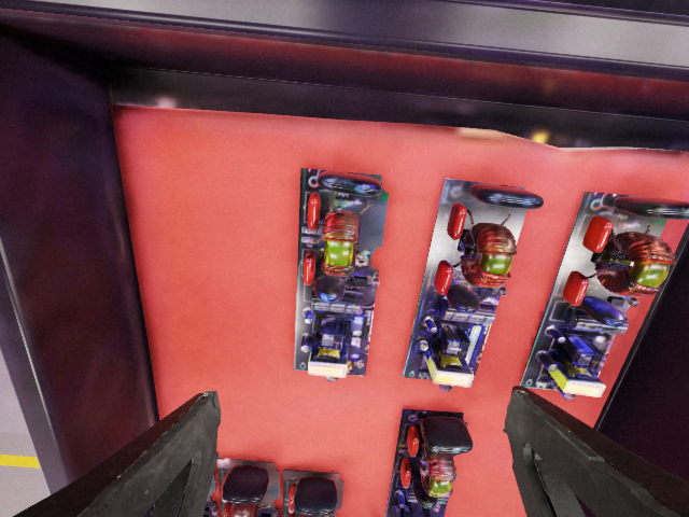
nearer the camera, point x=497, y=372 or point x=134, y=11:
point x=134, y=11
depth to point x=235, y=460:
34.1 cm
point x=113, y=182 camera range:
25.3 cm
